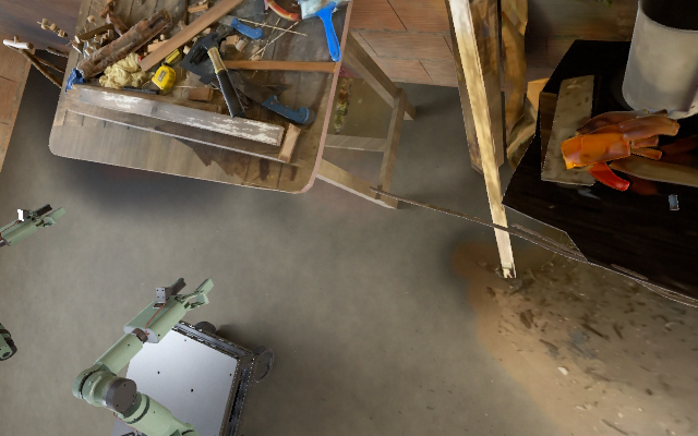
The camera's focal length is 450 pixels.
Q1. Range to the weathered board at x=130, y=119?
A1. 4.0 feet

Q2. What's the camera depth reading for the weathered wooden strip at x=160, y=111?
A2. 3.7 feet

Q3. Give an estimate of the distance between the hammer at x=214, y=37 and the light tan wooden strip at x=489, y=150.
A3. 2.6 feet

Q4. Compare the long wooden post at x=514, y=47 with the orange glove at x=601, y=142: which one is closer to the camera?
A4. The orange glove

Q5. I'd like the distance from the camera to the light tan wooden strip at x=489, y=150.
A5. 4.0 feet

